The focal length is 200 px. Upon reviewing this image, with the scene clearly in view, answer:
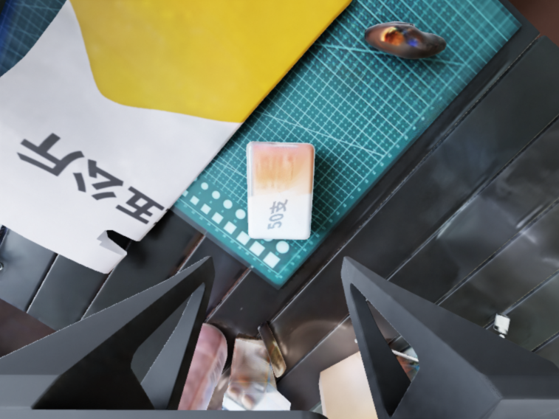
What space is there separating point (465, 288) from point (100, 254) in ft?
1.179

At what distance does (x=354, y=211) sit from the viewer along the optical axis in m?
0.187

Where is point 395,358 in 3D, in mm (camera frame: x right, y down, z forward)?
(49, 63, 83)

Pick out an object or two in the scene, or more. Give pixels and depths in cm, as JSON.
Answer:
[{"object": "white orange box", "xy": [282, 213], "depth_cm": 15.9}, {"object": "flat brownish block", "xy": [250, 353], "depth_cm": 22.4}, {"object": "thin dark brown bar", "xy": [263, 331], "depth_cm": 21.2}]

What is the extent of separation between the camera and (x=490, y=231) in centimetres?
18.2

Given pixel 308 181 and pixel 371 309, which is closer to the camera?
pixel 308 181

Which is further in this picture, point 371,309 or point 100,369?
point 371,309

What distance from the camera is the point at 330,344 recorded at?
0.726ft

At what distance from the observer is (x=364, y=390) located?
0.185 metres

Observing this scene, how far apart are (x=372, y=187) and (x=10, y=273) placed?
1.344 ft

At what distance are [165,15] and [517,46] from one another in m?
0.268

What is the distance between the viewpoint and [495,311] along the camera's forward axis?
19.9cm

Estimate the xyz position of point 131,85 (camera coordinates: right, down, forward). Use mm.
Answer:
(-116, -99, 156)

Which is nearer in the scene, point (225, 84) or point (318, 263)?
point (225, 84)

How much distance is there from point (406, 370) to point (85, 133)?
36.4 centimetres

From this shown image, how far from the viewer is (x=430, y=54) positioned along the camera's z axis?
5.40 inches

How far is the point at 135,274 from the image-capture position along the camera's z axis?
21.9 cm

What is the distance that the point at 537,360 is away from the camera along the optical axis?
0.136 ft
